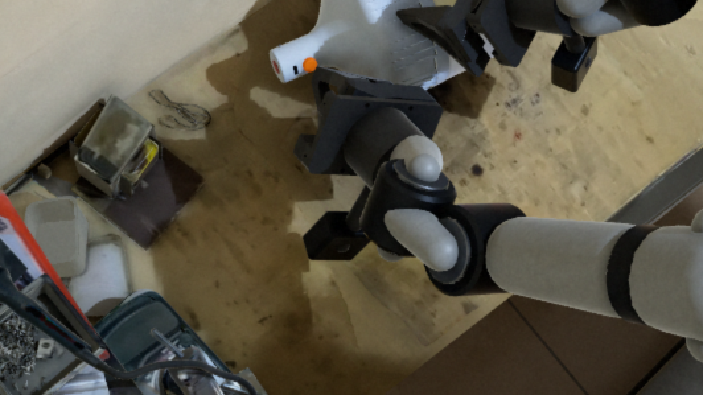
the spot at 689,374 depth from viewpoint: 2.16 meters.
depth to the metal parts tray at 60,363: 1.38 meters.
depth of the soldering iron at 32,312: 1.31 meters.
